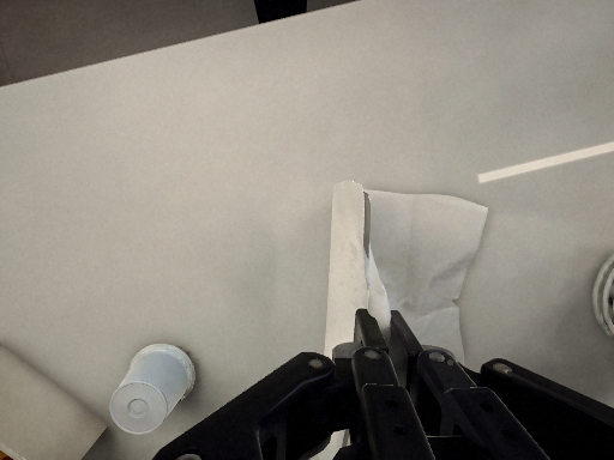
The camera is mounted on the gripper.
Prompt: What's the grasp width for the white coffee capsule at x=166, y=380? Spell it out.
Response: four centimetres

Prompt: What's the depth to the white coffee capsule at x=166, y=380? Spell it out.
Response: twenty-six centimetres

